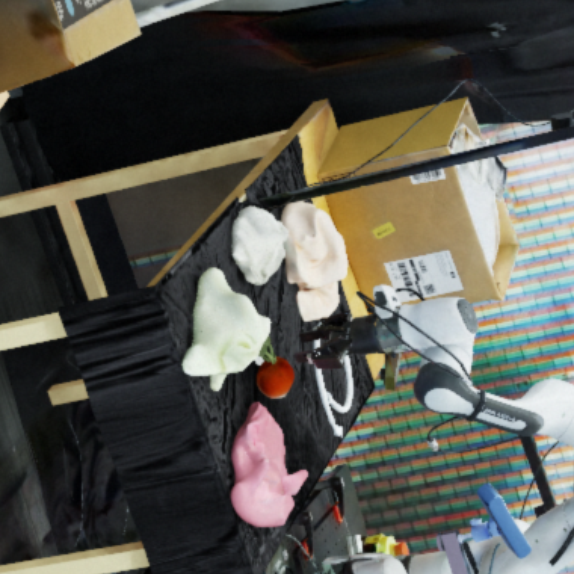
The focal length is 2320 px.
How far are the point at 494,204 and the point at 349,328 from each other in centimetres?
81.7

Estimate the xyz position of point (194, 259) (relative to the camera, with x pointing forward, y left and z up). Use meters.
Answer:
(4.381, 0.175, 0.053)

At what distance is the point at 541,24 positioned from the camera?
5205mm

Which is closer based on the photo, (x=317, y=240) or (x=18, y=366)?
(x=317, y=240)

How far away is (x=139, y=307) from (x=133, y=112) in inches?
57.42

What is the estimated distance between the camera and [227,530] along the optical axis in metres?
4.34

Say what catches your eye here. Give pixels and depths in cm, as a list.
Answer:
- white cloth (260, 239): 456.0 cm
- peach cloth (319, 249): 482.1 cm
- cardboard box (71, 21): 425.4 cm
- pink cloth (257, 482): 432.0 cm

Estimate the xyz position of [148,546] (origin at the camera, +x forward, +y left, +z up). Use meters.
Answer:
(4.392, 0.261, -0.490)

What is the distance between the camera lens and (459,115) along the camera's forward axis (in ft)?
16.77

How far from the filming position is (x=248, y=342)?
427.6 cm

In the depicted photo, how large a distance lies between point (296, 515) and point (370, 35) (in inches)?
50.30

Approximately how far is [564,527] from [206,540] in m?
0.74

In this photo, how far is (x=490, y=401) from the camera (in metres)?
4.36

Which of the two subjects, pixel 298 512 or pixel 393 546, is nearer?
pixel 298 512

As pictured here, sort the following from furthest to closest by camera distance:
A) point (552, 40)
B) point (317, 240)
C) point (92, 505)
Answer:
point (92, 505)
point (552, 40)
point (317, 240)

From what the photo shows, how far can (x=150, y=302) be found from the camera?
4206 millimetres

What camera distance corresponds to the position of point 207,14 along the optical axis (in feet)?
17.85

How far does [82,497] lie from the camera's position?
564.0cm
